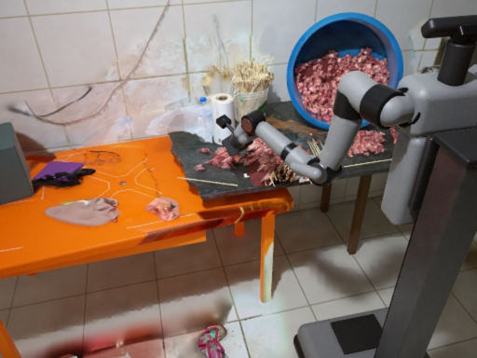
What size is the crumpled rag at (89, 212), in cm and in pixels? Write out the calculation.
True size ≈ 22.5 cm
Edge pixels: (55, 219), (115, 208)
Size in pixels = √((115 - 55)² + (219 - 208)²) = 61 px
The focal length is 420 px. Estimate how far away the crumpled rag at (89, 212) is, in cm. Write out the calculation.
Distance = focal length · true size / size in pixels = 420 · 22.5 / 61 = 154.9 cm
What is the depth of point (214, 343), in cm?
185.1
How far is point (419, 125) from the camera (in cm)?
98.9
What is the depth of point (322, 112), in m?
1.942
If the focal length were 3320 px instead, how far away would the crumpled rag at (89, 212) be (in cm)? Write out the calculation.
Distance = focal length · true size / size in pixels = 3320 · 22.5 / 61 = 1224.6 cm
